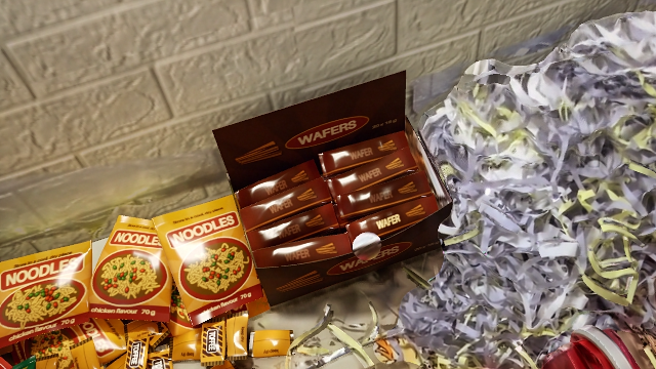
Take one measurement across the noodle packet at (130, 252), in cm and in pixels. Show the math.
Real size: about 11.4 cm
Opposite edges: (127, 319), (133, 217)
Apparent size = sqrt((133 - 127)^2 + (319 - 217)^2) = 102 px
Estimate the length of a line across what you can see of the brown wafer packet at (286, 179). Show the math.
Real size: about 9.8 cm
Opposite edges: (237, 199), (316, 168)
Apparent size = sqrt((316 - 237)^2 + (199 - 168)^2) = 85 px
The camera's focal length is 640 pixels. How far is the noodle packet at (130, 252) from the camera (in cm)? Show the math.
Depth = focal length * real size / apparent size = 640 * 11.4 / 102 = 71.5 cm
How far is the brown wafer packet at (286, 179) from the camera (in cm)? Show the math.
Depth = focal length * real size / apparent size = 640 * 9.8 / 85 = 73.8 cm
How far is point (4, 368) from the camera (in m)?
0.66
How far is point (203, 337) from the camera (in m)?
0.68
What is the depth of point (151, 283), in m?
0.69
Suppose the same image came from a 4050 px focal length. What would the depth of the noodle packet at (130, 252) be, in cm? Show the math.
Depth = focal length * real size / apparent size = 4050 * 11.4 / 102 = 452.6 cm
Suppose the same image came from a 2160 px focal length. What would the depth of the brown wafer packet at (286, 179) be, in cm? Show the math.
Depth = focal length * real size / apparent size = 2160 * 9.8 / 85 = 249.0 cm
